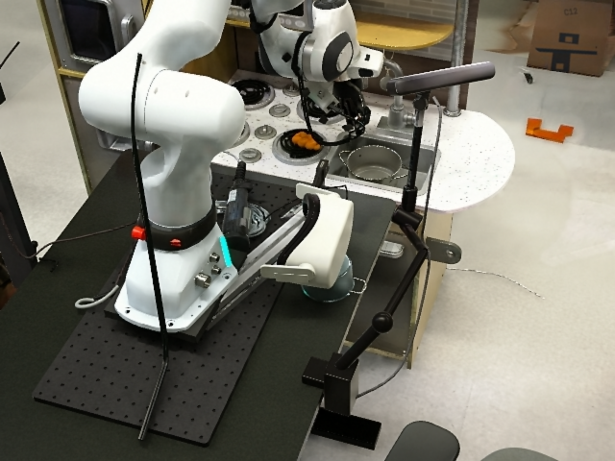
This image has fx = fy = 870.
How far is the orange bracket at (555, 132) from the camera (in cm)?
293.2
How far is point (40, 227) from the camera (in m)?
2.735
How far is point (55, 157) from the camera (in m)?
2.996
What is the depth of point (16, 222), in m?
1.534
